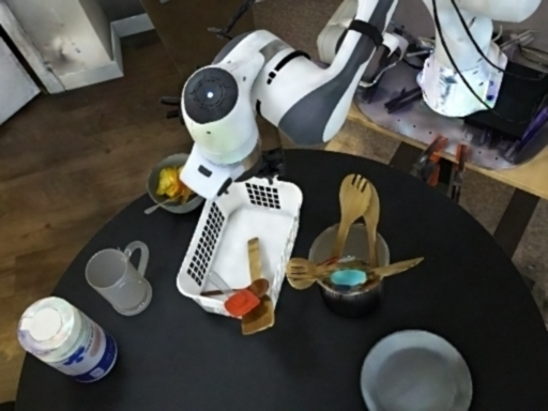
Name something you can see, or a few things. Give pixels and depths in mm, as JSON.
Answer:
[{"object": "white wipes canister", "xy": [59, 331], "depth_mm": 1136}, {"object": "wooden utensil", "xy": [370, 215], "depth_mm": 1138}, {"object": "clear mug", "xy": [105, 272], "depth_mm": 1324}, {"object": "orange spatula", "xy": [237, 306], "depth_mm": 1175}, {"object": "grey bowl", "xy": [152, 184], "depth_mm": 1446}]

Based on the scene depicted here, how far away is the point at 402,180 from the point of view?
141.7 cm

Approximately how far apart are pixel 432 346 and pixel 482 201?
1087 mm

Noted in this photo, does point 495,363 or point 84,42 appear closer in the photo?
point 495,363

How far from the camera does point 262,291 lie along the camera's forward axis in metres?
1.20

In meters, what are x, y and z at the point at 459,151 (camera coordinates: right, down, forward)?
(0.413, -0.120, 1.430)

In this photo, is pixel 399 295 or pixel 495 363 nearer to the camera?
pixel 495 363

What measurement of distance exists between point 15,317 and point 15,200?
485 millimetres

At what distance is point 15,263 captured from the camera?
2353 millimetres

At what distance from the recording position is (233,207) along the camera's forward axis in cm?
143.6

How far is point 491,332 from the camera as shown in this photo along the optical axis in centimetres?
123.1

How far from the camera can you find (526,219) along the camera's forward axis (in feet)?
6.71

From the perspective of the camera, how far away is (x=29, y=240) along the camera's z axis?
94.21 inches

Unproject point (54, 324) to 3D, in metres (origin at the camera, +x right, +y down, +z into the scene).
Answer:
(-0.390, 0.212, 1.142)

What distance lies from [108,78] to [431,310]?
1.91m

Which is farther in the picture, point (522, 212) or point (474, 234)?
point (522, 212)

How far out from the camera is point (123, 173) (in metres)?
2.47

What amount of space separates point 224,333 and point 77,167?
1.44 meters
